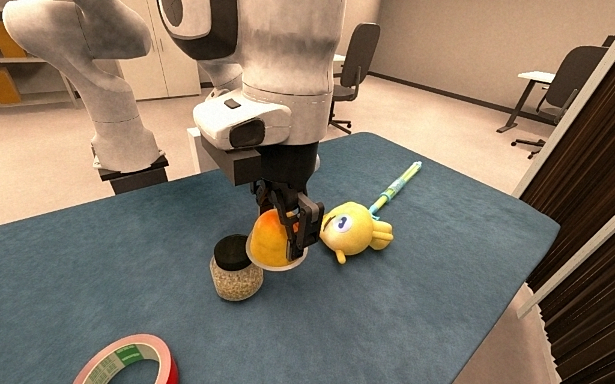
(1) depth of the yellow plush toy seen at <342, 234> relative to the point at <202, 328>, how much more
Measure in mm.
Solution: about 80 mm
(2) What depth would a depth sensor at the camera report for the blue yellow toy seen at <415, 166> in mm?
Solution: about 853 mm
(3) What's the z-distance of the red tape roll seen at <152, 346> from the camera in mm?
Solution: about 334 mm
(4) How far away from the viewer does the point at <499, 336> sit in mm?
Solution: about 1164 mm
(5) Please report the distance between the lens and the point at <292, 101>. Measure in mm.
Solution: about 215 mm
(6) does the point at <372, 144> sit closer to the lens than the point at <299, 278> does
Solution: no
